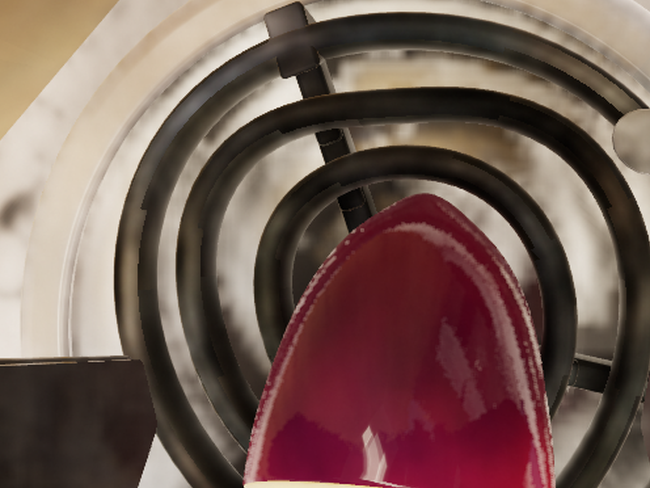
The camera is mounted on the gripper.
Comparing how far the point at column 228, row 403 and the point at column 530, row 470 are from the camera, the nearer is the point at column 530, row 470.
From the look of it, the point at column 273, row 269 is 14.0 cm from the camera.
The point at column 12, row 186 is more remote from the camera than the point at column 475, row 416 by 6.9 cm.
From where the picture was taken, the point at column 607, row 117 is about 13.2 cm away.
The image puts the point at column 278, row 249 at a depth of 14.0 cm.
